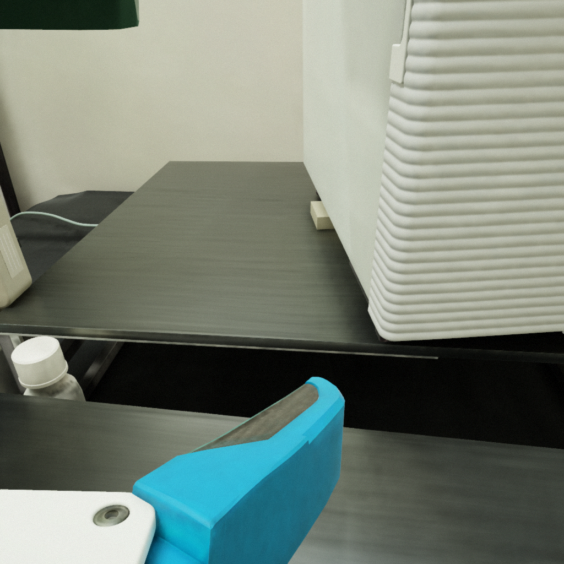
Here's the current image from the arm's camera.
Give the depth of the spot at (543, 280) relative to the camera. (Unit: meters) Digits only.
0.299
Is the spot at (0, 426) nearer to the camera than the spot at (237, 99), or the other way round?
spot at (0, 426)
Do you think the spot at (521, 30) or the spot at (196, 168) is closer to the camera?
spot at (521, 30)
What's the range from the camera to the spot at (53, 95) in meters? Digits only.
1.136
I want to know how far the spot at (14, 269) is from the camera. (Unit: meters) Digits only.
0.441
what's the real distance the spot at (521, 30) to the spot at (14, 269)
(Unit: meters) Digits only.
0.441
